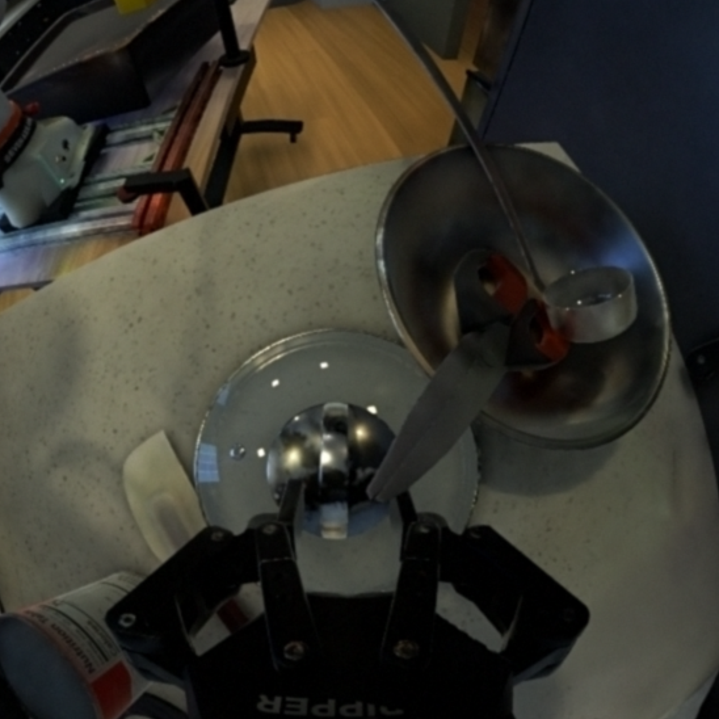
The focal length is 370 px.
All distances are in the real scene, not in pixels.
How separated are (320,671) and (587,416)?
19.5 cm

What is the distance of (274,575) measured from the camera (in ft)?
0.30

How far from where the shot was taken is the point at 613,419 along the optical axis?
6.55 inches

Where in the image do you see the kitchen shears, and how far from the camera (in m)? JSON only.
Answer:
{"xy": [486, 336], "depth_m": 0.183}

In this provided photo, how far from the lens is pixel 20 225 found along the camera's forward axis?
37.5 cm

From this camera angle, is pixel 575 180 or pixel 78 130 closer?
pixel 575 180

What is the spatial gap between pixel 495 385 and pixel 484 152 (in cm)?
14.6

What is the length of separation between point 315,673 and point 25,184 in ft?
2.08

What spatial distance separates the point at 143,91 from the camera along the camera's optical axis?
42.9cm

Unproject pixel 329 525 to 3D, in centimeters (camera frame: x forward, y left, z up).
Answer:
(15.6, 1.3, -7.6)

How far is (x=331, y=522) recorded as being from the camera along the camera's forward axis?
0.508ft

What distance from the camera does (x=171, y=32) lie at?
39.2 cm

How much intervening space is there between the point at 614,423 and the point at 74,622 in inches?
11.37

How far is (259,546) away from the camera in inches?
4.31

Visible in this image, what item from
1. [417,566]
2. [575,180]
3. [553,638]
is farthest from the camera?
[575,180]

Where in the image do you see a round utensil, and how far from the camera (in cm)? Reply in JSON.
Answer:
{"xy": [598, 301], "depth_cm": 22.7}

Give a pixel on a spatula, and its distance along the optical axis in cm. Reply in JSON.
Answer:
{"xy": [179, 511], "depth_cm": 19.6}

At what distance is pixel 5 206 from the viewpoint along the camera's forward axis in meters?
0.34

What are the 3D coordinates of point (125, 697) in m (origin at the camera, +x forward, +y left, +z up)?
(0.096, 0.110, -0.164)

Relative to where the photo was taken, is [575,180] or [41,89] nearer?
[575,180]
